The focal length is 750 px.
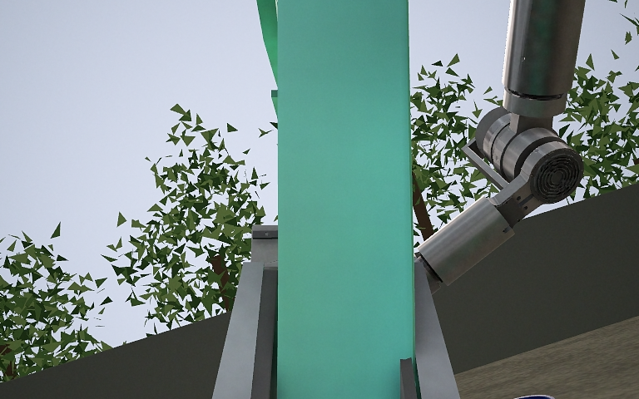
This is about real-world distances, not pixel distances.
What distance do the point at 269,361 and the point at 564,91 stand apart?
2.665 ft

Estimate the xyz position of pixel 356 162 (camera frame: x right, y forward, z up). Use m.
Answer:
(0.006, 0.130, 0.006)

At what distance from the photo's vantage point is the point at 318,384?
0.127 meters

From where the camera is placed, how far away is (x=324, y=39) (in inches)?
5.16

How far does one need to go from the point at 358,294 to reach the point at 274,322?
0.018m

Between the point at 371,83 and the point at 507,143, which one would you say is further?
the point at 507,143

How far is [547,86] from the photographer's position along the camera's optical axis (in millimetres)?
859

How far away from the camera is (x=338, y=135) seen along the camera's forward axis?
0.426 ft

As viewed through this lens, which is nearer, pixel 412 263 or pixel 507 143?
pixel 412 263

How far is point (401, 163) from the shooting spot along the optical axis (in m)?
0.130

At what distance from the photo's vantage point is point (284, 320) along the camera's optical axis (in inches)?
5.03

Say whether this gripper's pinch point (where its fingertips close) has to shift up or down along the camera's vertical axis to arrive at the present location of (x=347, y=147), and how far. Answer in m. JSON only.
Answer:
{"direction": "up", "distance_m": 0.028}

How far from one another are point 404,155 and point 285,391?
0.149 feet

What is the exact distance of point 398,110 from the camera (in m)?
0.130

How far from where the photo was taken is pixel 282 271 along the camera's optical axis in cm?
12.8

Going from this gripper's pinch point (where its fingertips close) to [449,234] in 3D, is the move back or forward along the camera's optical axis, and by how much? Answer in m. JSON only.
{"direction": "forward", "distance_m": 0.734}

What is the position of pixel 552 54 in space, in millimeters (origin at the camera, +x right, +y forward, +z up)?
(262, 841, 163)

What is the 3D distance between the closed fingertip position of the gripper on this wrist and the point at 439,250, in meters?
0.745

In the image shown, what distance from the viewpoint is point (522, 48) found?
0.851 m

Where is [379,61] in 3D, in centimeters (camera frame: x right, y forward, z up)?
(1.1, 13.1, 2.4)

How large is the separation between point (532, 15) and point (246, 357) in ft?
2.549

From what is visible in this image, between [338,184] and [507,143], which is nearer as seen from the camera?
[338,184]

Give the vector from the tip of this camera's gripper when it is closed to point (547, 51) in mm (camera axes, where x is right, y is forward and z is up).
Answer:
(253, 686, 186)

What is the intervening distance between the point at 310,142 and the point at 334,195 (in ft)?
0.033
